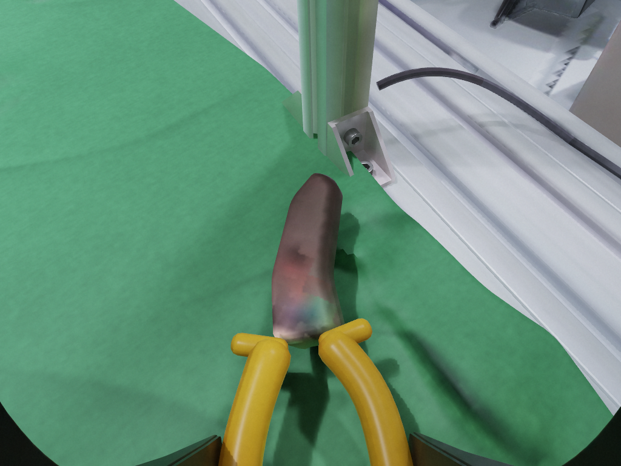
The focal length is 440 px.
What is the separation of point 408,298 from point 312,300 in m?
0.057

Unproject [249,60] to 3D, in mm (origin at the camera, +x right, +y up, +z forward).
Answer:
(-46, 131, 335)

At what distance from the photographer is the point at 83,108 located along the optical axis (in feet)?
1.014

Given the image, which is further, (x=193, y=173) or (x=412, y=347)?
(x=193, y=173)

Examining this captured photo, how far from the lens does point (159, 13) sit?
0.380m

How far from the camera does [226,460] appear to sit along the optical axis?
0.462 feet

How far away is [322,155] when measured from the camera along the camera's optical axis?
10.80 inches

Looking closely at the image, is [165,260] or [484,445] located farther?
[165,260]

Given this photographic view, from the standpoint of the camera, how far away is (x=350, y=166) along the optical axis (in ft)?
0.837

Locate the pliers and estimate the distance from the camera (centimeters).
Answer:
(304, 264), 18.4 centimeters

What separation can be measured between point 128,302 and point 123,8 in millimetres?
296

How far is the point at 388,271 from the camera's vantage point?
0.217 metres

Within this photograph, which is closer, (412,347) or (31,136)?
(412,347)

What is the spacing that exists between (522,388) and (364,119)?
163 mm

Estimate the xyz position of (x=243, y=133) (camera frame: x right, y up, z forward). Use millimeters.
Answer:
(-44, 65, 288)

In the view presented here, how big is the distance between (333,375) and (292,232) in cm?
6.6

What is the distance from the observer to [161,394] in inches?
7.58

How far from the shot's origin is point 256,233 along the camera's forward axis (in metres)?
0.241
